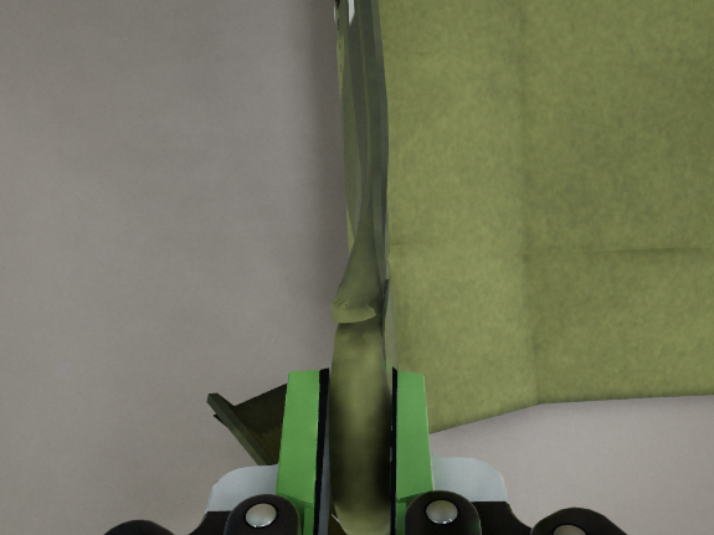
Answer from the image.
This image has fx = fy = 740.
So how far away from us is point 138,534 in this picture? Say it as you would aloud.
One hundred sixteen millimetres.
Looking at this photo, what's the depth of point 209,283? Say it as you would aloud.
Three hundred forty-four millimetres.
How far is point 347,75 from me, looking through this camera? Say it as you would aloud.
Two hundred sixteen millimetres.
